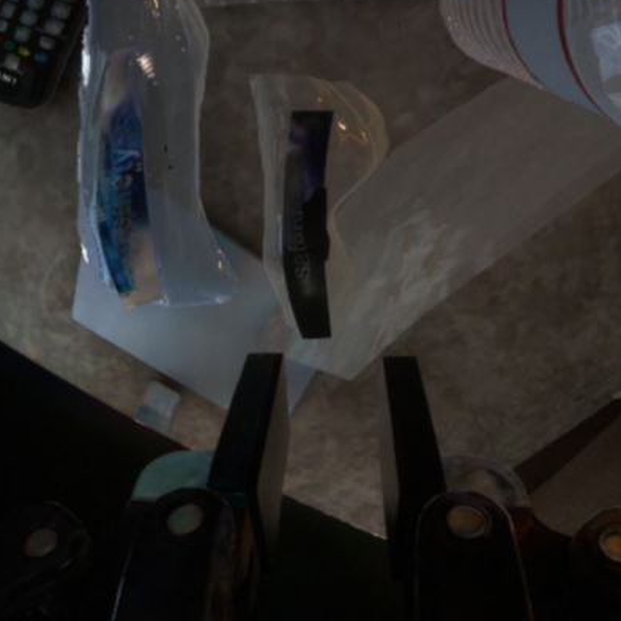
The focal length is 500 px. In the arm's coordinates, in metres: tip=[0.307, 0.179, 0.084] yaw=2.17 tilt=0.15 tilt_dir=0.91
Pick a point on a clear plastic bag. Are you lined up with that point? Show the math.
Clear plastic bag: pixel (131, 74)
Where the gripper would land: (324, 174)
Error right in the picture ≈ -0.073 m
Error up in the picture ≈ 0.052 m
Picture right, in the arm's axes = (cos(yaw), sin(yaw)) = (cos(2.17), sin(2.17)) = (-0.564, 0.826)
Picture up, in the arm's axes = (-sin(yaw), cos(yaw)) = (-0.826, -0.564)
Move = error right × picture right + error up × picture up = -0.073 × (-0.564, 0.826) + 0.052 × (-0.826, -0.564) = (-0.002, -0.090) m
Target = tip + move = (0.307, 0.179) + (-0.002, -0.090) = (0.305, 0.089) m
Length of the move = √((-0.002)² + (-0.090)²) = 0.090 m
Lined up (within 0.02 m)? 0.090 ≥ 0.02, so no
